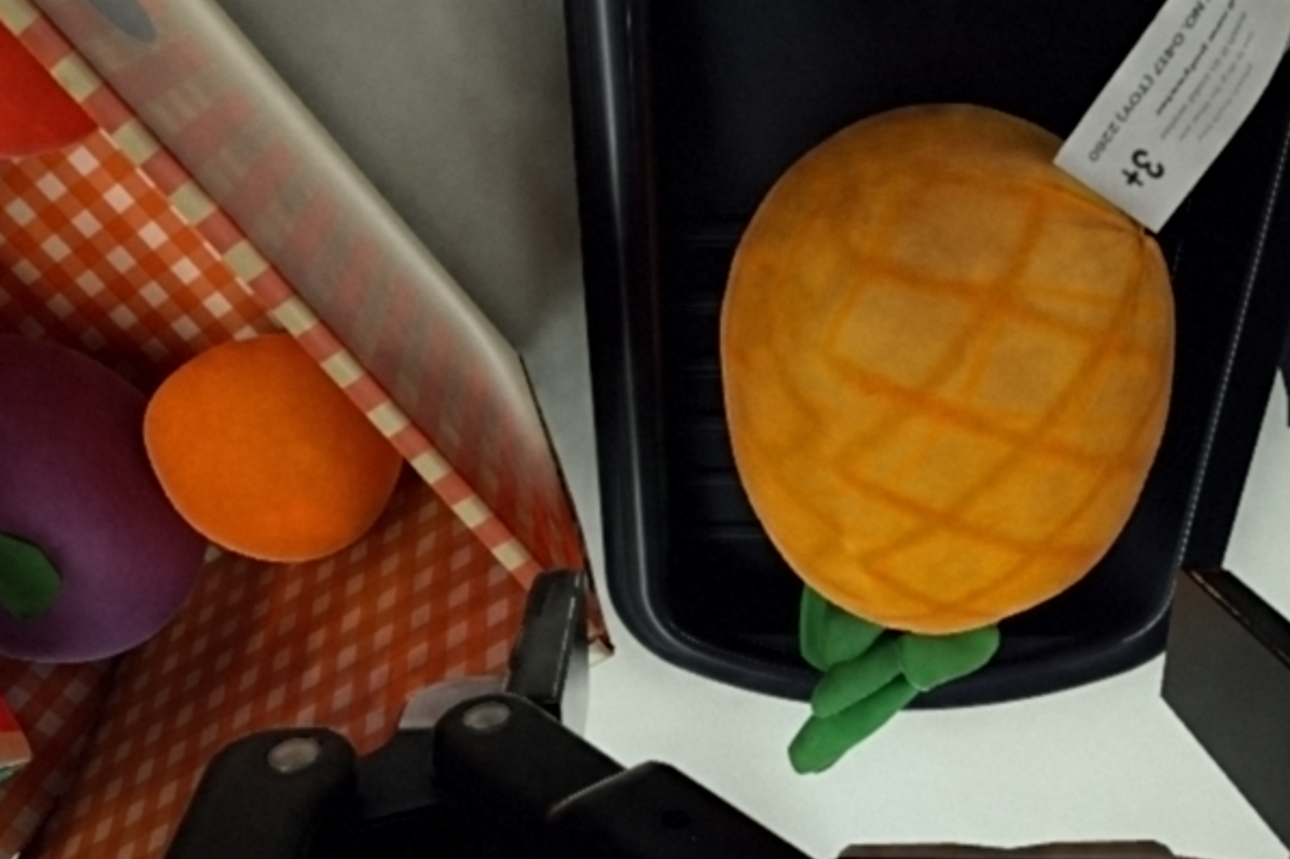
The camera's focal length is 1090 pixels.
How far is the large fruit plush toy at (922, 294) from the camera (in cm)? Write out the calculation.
Actual size: about 7.8 cm
Endpoints: (750, 224), (1168, 395)
Size in the image = sqrt((1168 - 750)^2 + (395 - 224)^2) = 452 px
Depth = focal length * actual size / size in the image = 1090 * 7.8 / 452 = 18.8 cm
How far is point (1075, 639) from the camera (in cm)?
28.7
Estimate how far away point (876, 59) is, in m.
0.238
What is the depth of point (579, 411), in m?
0.287
